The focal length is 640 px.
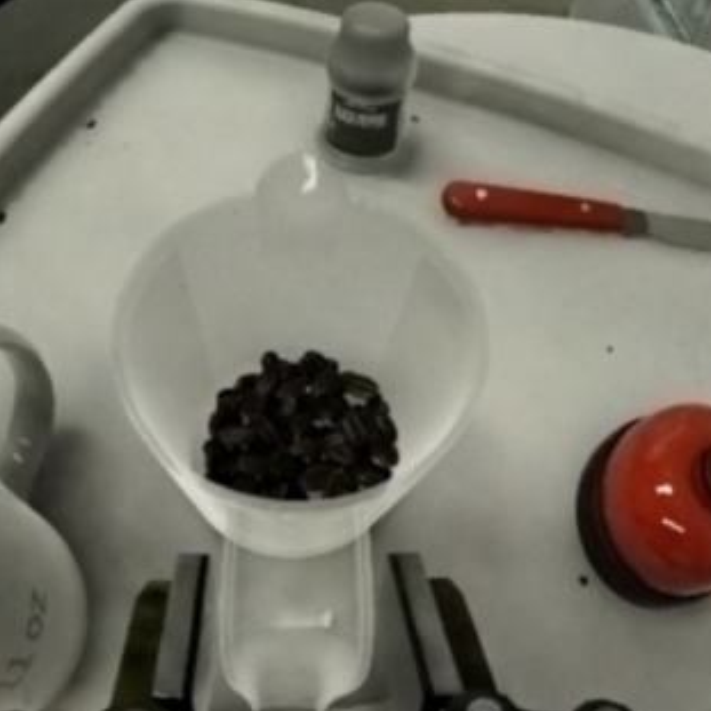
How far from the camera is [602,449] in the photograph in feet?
0.699

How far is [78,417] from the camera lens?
0.681 ft

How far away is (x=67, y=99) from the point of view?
0.864 feet

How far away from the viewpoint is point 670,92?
0.351 meters

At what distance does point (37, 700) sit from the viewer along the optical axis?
148mm

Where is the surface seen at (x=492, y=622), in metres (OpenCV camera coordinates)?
(0.045, 0.086, 0.191)

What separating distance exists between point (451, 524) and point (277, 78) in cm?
23.4

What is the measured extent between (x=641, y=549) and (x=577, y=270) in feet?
0.416

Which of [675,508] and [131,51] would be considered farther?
[131,51]

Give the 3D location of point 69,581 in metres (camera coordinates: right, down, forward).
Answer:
(-0.080, 0.068, 0.164)

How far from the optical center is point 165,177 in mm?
265

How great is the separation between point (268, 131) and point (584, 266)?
0.519 feet

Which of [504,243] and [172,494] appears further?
[504,243]

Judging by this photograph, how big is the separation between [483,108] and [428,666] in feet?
0.907

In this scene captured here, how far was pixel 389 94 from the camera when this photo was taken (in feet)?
0.791

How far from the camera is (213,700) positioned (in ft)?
0.557

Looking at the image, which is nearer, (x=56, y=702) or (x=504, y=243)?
(x=56, y=702)
